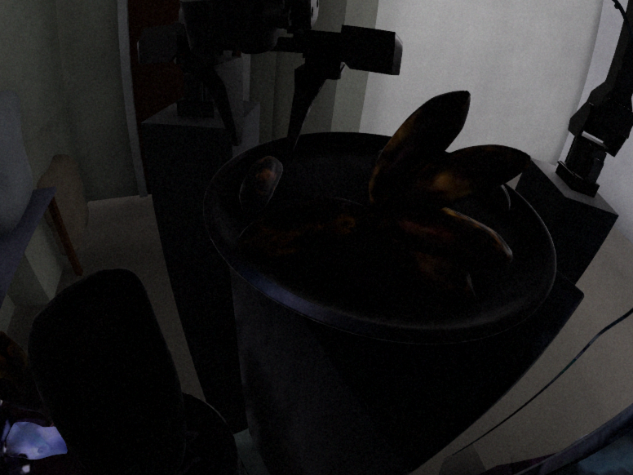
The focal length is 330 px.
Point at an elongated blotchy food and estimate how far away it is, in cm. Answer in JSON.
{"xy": [265, 186], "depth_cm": 25.3}
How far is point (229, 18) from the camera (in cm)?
13.1
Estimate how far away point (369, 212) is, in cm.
19.6
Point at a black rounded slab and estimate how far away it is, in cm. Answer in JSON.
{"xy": [112, 368], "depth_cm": 31.9}
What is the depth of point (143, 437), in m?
0.319
